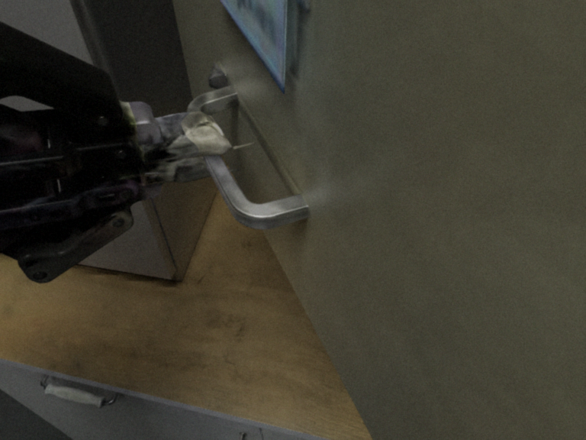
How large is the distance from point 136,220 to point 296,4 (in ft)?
1.781

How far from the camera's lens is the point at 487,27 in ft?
0.259

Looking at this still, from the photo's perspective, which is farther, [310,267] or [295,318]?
[295,318]

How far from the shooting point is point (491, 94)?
0.273 ft

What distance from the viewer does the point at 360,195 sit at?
14.9 centimetres

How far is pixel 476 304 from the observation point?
0.110m

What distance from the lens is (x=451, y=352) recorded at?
0.129m

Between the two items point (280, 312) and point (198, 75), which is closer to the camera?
point (198, 75)

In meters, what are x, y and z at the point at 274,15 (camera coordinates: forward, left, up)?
(0.150, 0.006, 0.065)

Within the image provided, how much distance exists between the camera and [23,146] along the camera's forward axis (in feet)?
0.602

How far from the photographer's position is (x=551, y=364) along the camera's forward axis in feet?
0.304

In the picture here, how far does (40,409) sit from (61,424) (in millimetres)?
120

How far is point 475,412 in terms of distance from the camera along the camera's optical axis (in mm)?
128

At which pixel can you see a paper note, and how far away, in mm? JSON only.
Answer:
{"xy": [268, 33], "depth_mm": 159}

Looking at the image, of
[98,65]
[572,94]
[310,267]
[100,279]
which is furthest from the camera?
[100,279]

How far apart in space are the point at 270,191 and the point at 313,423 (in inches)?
19.95

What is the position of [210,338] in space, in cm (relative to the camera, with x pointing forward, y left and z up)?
(74.2, 12.9, -18.7)
